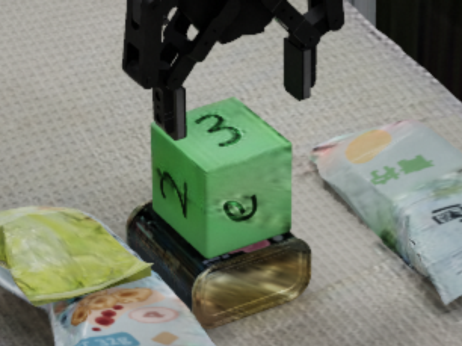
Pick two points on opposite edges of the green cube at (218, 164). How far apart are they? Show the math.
True size: about 9.7 cm
Edge pixels: (200, 107), (244, 246)
Apparent size = sqrt((244 - 200)^2 + (246 - 107)^2) = 146 px
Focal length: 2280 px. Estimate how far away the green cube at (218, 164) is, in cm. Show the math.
Depth = focal length * true size / apparent size = 2280 * 9.7 / 146 = 151.5 cm
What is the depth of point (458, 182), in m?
1.596
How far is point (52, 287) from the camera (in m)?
1.429
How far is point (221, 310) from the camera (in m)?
1.499
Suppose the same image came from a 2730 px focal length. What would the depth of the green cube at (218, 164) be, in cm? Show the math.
Depth = focal length * true size / apparent size = 2730 * 9.7 / 146 = 181.4 cm
